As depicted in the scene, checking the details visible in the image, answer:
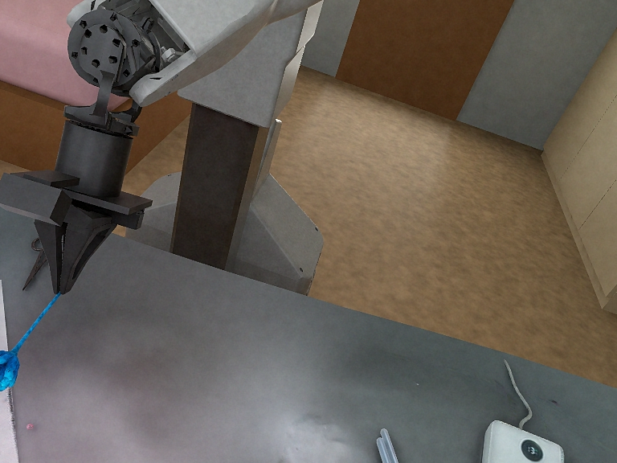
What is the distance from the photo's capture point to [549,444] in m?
0.47

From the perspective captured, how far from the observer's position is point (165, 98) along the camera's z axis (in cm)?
210.4

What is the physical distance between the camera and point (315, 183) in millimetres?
2308

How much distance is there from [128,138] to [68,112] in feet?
0.17

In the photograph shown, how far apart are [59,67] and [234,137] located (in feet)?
3.33

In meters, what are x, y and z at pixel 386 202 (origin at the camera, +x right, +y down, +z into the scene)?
(0.356, -0.130, 2.349)

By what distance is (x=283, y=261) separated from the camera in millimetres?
1230

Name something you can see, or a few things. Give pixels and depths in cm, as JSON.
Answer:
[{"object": "blue pipe cleaner flower", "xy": [7, 370], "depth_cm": 39.3}]

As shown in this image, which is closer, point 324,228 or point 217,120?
point 217,120

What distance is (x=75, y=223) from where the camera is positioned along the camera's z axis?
0.44 metres

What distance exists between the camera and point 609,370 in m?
1.86

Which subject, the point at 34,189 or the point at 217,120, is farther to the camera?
the point at 217,120

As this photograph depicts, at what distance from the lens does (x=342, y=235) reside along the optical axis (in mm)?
2051

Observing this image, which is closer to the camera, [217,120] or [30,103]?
[217,120]

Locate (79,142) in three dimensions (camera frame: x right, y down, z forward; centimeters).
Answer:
(-19.1, -7.4, 42.9)

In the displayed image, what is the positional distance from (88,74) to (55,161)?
1541 millimetres

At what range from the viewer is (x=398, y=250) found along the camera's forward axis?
81.87 inches

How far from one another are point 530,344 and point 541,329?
121 millimetres
